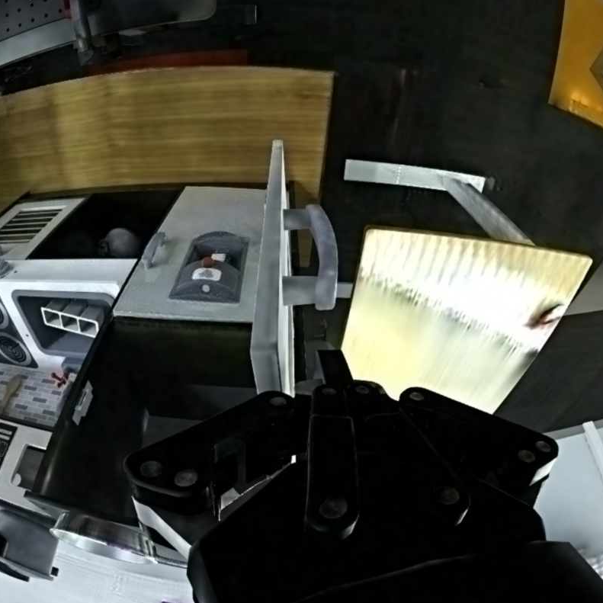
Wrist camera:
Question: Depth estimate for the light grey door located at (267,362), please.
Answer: 0.115m

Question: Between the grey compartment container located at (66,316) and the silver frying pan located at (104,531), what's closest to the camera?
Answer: The silver frying pan

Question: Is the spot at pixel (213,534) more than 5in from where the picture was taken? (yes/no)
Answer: No

